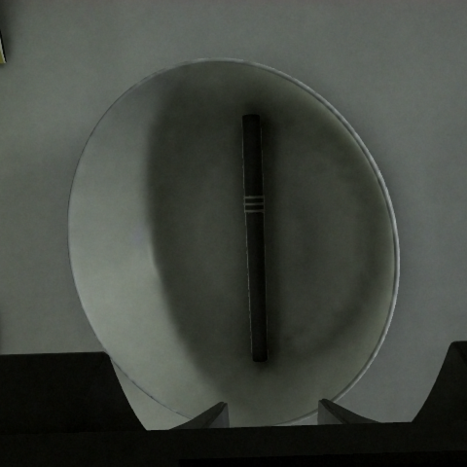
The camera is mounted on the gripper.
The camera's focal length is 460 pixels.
Could you say whether the spot at (319, 360) or the spot at (434, 150) is closer to the end effector tips? spot at (319, 360)
State the lateral offset of the dark grey rod @ (259, 322) with respect to the gripper tips. I need it in millimeters. left 5
